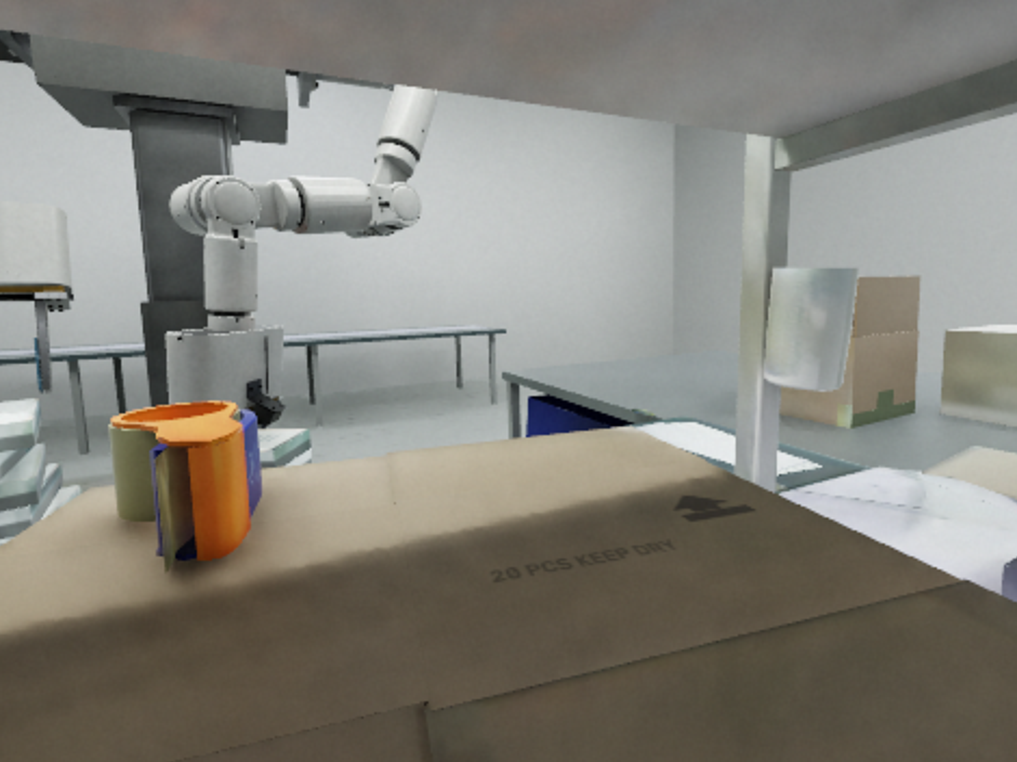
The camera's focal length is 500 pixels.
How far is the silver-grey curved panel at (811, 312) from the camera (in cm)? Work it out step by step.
Physical size ≈ 12.0 cm
Edges: (803, 389), (816, 268)
Apparent size = √((816 - 803)² + (389 - 268)²) = 122 px
Depth = focal length × physical size / apparent size = 500 × 12.0 / 122 = 49.2 cm
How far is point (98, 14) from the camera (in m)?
0.264
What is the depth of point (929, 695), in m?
0.158
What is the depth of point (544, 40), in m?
0.305
